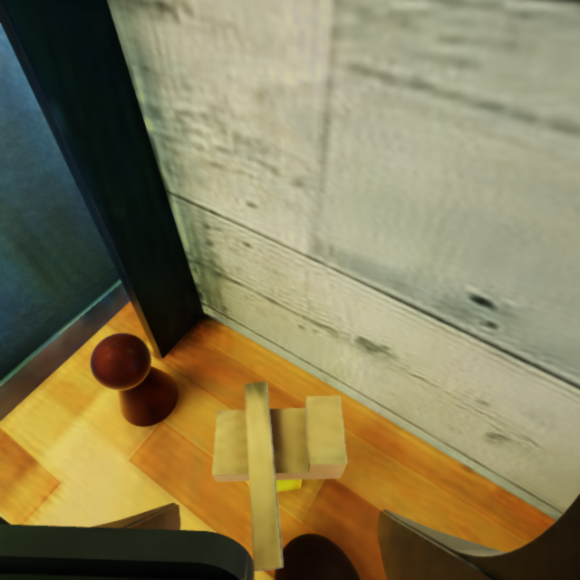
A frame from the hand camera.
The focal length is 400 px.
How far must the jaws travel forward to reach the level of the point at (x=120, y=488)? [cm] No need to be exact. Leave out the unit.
7
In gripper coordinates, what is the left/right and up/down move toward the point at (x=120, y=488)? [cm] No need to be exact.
left by 10; down by 6
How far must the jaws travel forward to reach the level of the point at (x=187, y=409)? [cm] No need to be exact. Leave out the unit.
11
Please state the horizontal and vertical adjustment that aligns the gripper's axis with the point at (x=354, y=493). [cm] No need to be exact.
right by 4; down by 6
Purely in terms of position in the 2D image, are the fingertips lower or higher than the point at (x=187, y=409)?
Lower.
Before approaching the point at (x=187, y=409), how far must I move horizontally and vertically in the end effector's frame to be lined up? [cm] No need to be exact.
left by 7; down by 4
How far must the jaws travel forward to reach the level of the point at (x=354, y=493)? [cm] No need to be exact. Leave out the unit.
7
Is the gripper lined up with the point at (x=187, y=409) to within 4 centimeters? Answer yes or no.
No.
